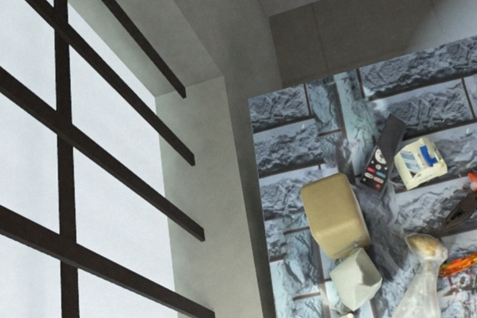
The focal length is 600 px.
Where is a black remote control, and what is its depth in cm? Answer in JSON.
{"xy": [383, 156], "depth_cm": 100.0}
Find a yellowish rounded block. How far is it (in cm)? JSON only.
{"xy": [321, 203], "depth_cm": 88.2}
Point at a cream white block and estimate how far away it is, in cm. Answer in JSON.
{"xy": [412, 168], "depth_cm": 93.5}
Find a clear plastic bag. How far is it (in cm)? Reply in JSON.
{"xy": [414, 308], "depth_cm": 91.2}
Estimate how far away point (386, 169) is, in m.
0.990
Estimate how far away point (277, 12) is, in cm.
219.2
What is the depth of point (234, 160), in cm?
116.1
